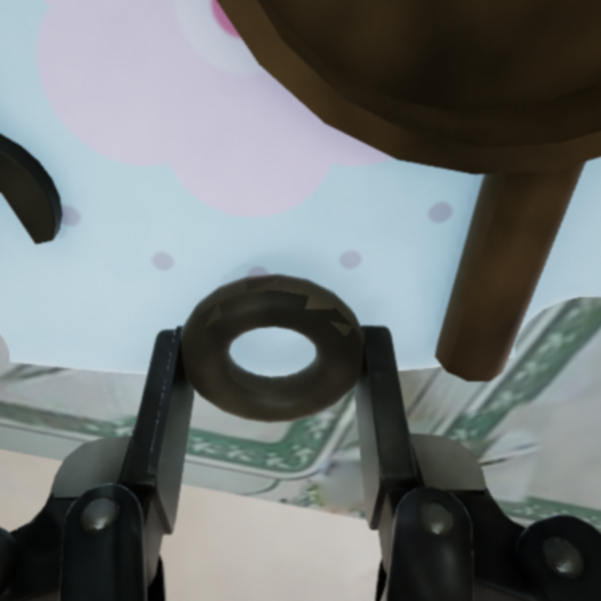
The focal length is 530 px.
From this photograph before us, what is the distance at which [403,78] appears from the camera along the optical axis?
0.102 metres

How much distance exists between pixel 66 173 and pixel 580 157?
0.103 metres

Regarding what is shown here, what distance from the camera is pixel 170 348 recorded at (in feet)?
0.364

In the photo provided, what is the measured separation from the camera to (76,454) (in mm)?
97

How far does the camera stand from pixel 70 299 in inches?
5.42

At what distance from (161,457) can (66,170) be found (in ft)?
0.217

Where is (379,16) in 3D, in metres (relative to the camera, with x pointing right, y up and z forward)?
(0.014, 0.051, 0.095)

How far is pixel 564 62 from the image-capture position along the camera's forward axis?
0.101 m

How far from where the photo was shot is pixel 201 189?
11.9cm

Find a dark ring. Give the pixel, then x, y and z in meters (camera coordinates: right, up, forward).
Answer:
(212, 332), at (-0.018, -0.006, 0.106)

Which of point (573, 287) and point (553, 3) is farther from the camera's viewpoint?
point (573, 287)

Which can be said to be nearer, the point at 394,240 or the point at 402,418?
the point at 402,418

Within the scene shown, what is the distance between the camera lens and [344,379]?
0.377 ft

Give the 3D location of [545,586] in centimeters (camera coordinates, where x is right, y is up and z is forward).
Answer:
(3.5, -4.1, 7.7)

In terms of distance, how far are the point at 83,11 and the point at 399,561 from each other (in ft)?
0.354

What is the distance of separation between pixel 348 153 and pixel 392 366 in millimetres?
46

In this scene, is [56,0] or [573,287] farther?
[573,287]

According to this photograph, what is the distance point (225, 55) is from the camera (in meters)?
0.102
